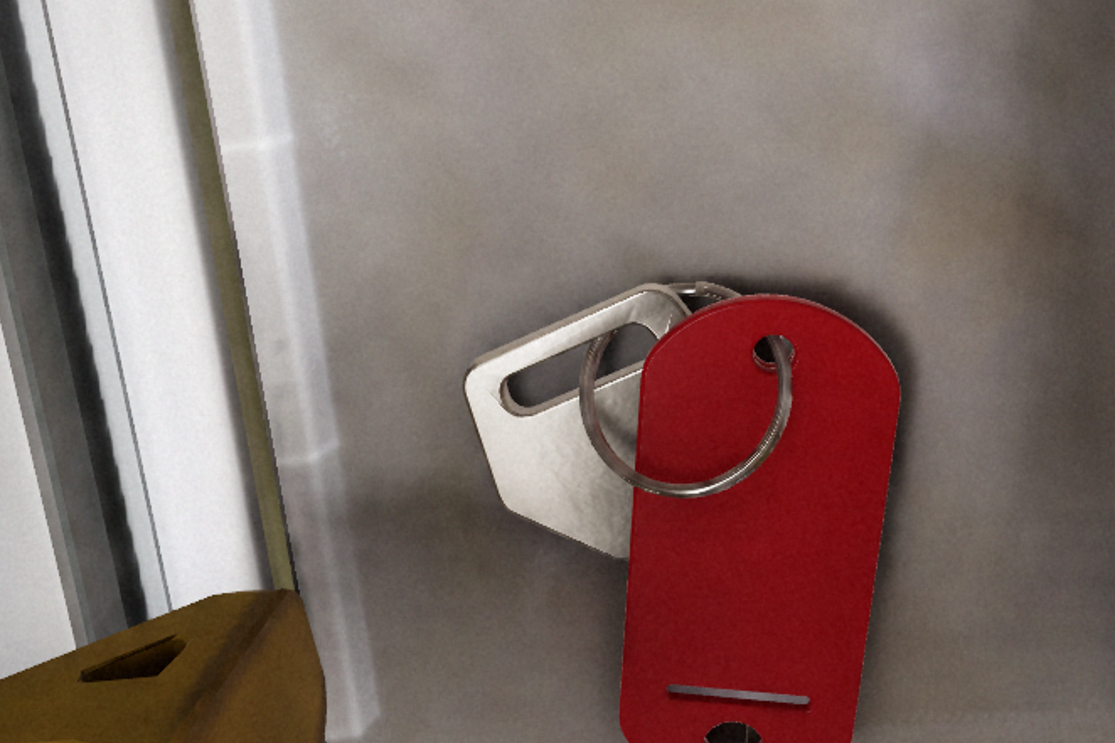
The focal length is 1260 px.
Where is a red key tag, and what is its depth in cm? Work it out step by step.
Position in the image: (671, 459)
Endpoints: (507, 509), (877, 561)
Size in pixels = sqrt((877 - 507)^2 + (561 - 509)^2) = 374 px
Actual size ≈ 3.3 cm
Distance = focal length * actual size / size in pixels = 1260 * 3.3 / 374 = 11.1 cm
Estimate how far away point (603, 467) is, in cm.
11.1
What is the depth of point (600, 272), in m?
0.111
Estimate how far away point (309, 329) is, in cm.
11.2
